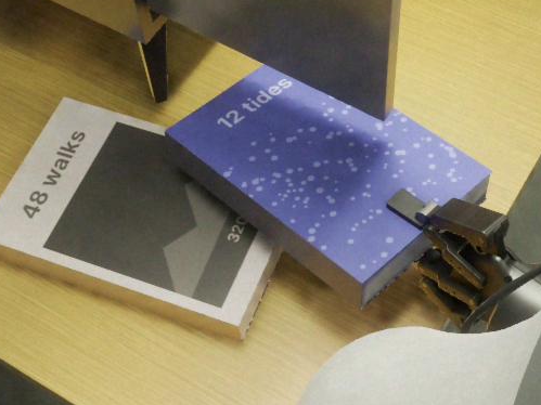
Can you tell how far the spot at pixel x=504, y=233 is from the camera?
Its depth is about 73.2 cm.
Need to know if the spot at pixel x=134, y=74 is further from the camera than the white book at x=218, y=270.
yes
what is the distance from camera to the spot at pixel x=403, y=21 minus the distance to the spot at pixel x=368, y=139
The gap is 19.2 cm.
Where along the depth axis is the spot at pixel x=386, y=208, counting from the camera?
Approximately 79.8 cm.
